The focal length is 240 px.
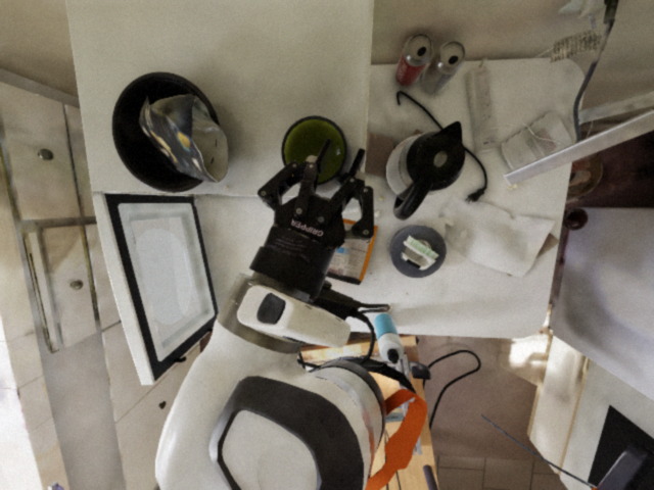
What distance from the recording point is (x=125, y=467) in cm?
111.3

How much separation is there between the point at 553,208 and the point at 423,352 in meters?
1.221

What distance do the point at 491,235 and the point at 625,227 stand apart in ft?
2.931

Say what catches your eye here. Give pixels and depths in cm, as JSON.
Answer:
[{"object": "silver soda can", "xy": [449, 52], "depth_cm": 54.5}, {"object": "white desk lamp", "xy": [526, 146], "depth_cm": 65.9}, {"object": "red soda can", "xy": [409, 67], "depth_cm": 57.7}, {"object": "off-white sheet", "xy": [492, 236], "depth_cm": 70.4}, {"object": "black kettle", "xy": [423, 163], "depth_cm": 49.6}, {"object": "crumpled chip bag", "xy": [188, 121], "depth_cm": 32.5}]

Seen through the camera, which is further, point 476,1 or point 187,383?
point 476,1

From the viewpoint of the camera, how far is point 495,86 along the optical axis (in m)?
0.651

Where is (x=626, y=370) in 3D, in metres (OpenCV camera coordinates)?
(1.285, 0.536, 1.042)

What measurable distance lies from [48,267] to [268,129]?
3.121 ft

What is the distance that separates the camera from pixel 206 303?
76.9cm

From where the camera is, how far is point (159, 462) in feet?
0.626

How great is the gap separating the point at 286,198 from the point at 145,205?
1.165ft

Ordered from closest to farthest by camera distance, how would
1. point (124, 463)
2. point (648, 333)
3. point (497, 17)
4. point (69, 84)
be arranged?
point (497, 17) < point (69, 84) < point (648, 333) < point (124, 463)

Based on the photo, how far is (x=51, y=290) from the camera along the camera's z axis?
0.820 metres

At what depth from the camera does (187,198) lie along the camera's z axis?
2.372 feet

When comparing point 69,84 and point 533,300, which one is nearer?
point 533,300

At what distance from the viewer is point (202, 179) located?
38.3cm

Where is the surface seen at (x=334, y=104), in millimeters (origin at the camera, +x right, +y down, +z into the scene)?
(13, -236, 408)

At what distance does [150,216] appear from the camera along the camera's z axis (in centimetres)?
59.8
